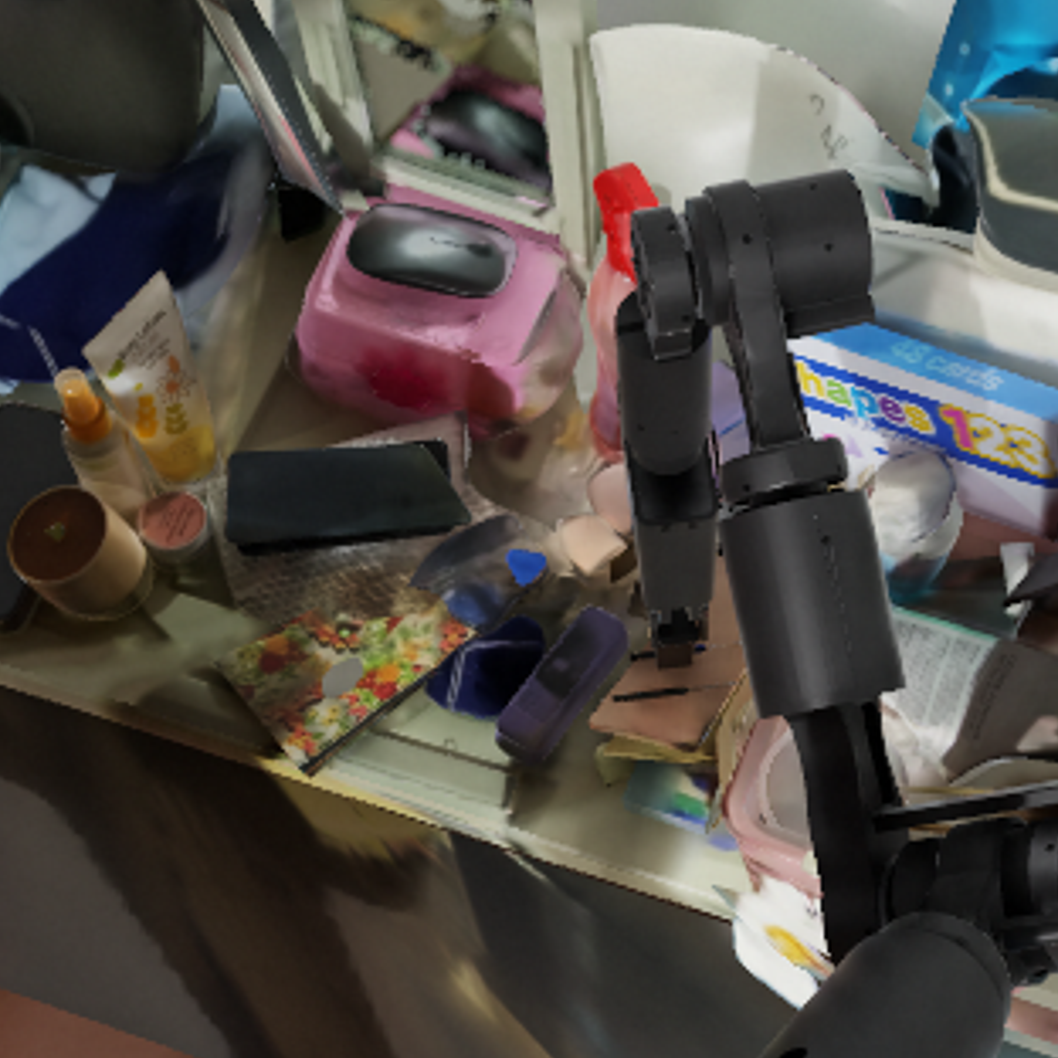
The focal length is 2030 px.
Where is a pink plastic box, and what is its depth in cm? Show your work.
Position in the image: (364, 350)
Endpoints: (305, 293), (579, 355)
Size in pixels = √((579 − 305)² + (355 − 293)²) = 281 px
Physical size ≈ 18.9 cm
Depth = focal length × physical size ÷ size in pixels = 2030 × 18.9 ÷ 281 = 136.5 cm
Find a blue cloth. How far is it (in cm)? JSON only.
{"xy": [45, 218], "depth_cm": 144.4}
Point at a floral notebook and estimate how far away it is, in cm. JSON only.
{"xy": [361, 683], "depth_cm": 132.4}
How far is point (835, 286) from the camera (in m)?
0.93
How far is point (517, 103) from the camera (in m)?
1.29
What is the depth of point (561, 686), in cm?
130.1
